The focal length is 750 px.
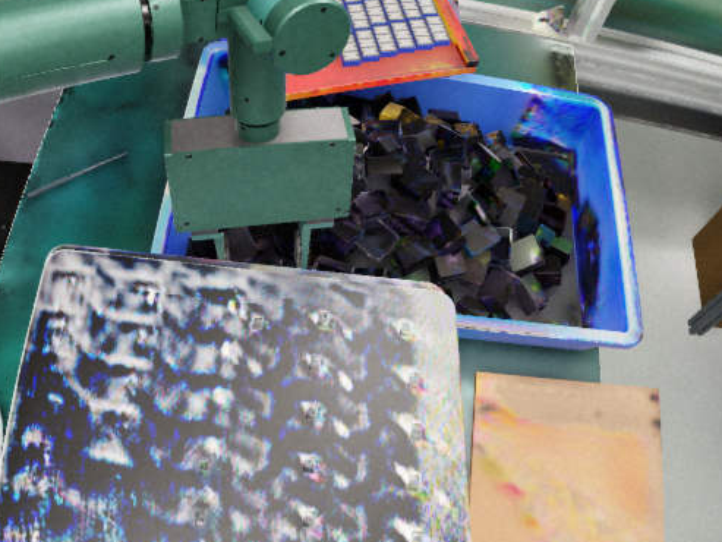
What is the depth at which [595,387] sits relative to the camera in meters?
0.822

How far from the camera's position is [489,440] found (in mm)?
780

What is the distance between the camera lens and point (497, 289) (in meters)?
0.817

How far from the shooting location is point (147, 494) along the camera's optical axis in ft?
1.670

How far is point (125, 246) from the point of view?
850 millimetres

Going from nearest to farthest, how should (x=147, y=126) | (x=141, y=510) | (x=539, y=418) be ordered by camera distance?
(x=141, y=510) → (x=539, y=418) → (x=147, y=126)

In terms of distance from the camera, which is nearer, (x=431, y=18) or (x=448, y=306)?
(x=448, y=306)

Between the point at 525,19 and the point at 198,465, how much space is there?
86.5cm

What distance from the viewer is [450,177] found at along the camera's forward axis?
776 mm

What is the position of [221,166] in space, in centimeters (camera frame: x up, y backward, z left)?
(8.2, -58.1, 10.9)

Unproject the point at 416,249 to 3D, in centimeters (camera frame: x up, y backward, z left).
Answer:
(2.2, -76.8, -5.7)

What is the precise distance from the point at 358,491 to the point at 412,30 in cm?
53.7

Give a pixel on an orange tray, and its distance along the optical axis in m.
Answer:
(419, 65), 0.823 m

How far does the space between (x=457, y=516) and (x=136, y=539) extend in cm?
23.2

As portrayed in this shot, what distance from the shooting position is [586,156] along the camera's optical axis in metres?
0.932

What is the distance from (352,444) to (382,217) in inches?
11.19

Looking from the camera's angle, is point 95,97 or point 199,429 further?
point 95,97

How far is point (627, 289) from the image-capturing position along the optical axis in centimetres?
78.8

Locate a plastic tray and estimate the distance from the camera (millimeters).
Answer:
(87, 451), 518 millimeters
